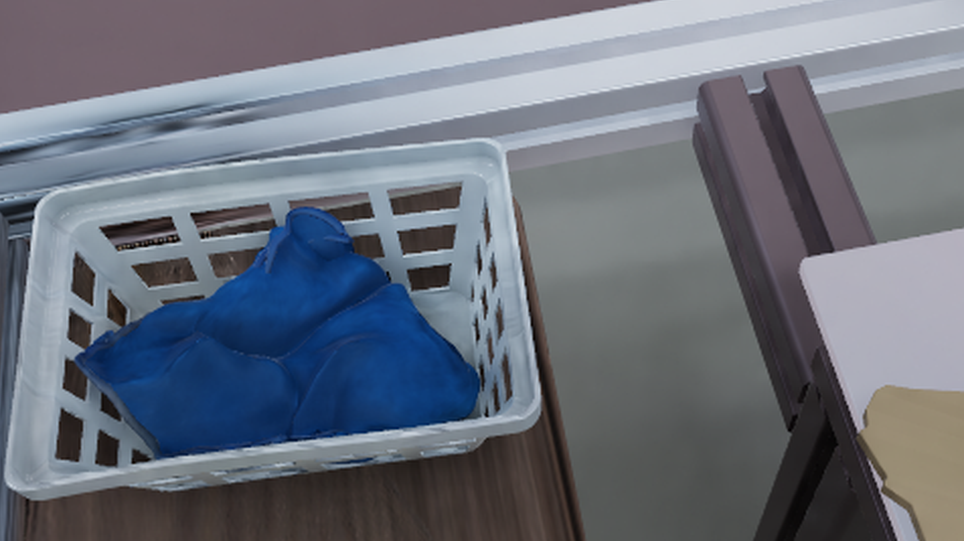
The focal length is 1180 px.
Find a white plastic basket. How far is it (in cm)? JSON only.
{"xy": [77, 211], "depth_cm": 37.8}
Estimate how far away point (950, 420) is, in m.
0.28
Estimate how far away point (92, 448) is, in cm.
35.4
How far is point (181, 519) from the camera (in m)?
0.38
